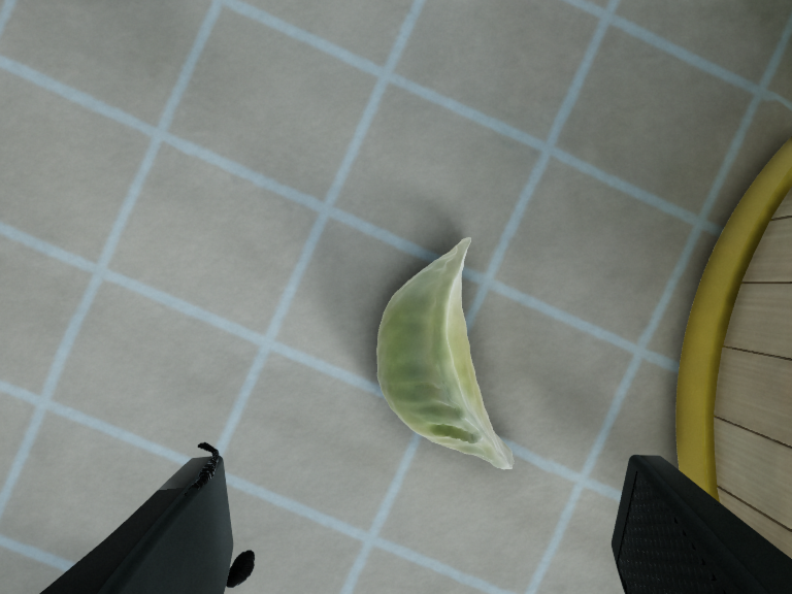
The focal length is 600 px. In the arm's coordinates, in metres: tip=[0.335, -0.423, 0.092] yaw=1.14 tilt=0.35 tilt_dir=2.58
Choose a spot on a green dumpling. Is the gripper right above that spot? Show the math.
Green dumpling: pixel (426, 344)
Where the gripper would land: (406, 422)
Gap right in the picture ~ 0.004 m
Gap up in the picture ~ 0.020 m
Picture right, in the arm's axes = (cos(yaw), sin(yaw)) = (cos(1.14), sin(1.14)) = (0.418, 0.909)
Picture up, in the arm's axes = (-sin(yaw), cos(yaw)) = (-0.909, 0.418)
Move = gap right * picture right + gap up * picture up = 0.004 * (0.418, 0.909) + 0.020 * (-0.909, 0.418) = (-0.017, 0.012) m
Goal = tip + move = (0.335, -0.423) + (-0.017, 0.012) = (0.318, -0.411) m
Distance to move = sqrt((-0.017)**2 + 0.012**2) = 0.021 m
Lined up (within 0.02 m)? 0.021 >= 0.02, so no
